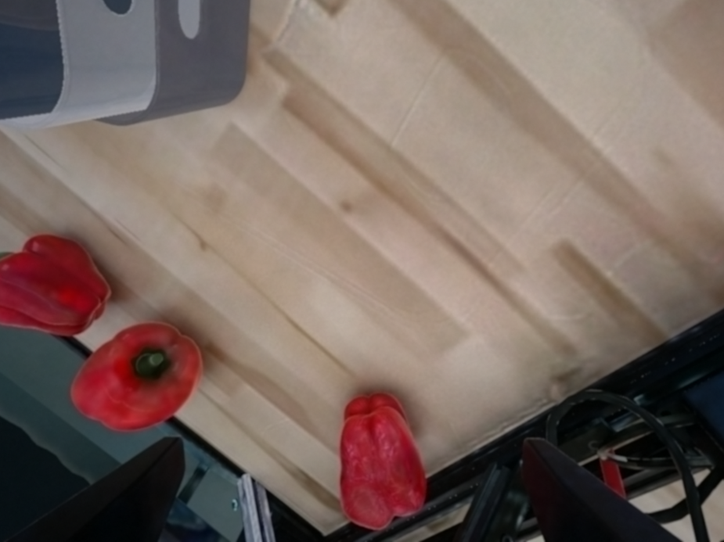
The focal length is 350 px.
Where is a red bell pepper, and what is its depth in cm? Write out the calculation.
Location: (383, 461)
Edges: (340, 461), (421, 460)
Apparent span = sqrt((421 - 340)^2 + (461 - 460)^2) = 81 px
Actual span: about 5.7 cm
Depth = focal length * actual span / apparent span = 350 * 5.7 / 81 = 24.6 cm
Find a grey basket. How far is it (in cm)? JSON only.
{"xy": [192, 86], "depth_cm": 16.2}
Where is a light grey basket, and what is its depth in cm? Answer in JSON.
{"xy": [99, 88], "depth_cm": 11.8}
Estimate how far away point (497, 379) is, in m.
0.252
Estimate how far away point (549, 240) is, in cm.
21.0
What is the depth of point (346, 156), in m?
0.218
